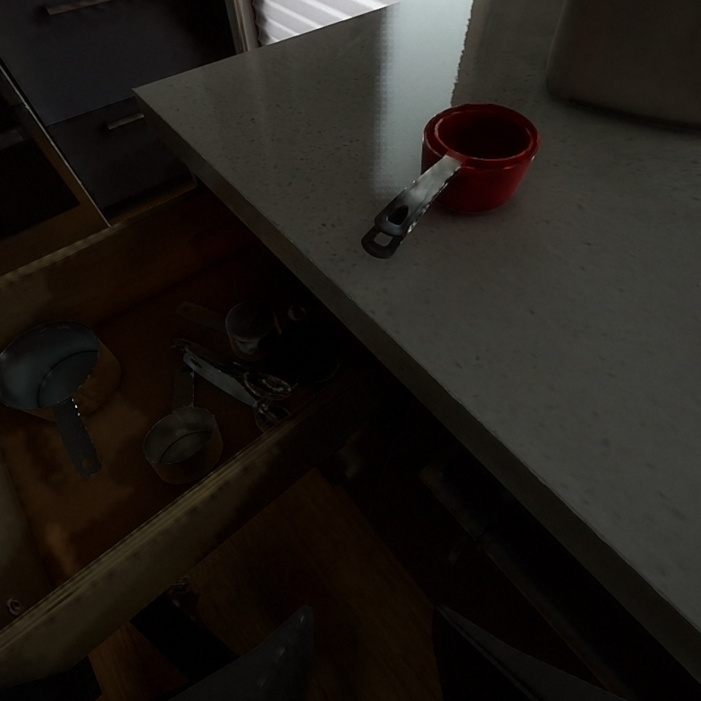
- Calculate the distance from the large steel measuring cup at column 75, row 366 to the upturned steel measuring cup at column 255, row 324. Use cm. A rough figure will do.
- 18 centimetres
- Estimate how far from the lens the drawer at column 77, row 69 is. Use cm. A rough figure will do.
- 113 centimetres
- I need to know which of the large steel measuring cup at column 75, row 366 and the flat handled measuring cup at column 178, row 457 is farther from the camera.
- the large steel measuring cup
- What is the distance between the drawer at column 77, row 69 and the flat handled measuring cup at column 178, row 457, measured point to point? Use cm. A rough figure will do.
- 140 centimetres
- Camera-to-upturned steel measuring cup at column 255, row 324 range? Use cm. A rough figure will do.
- 36 centimetres
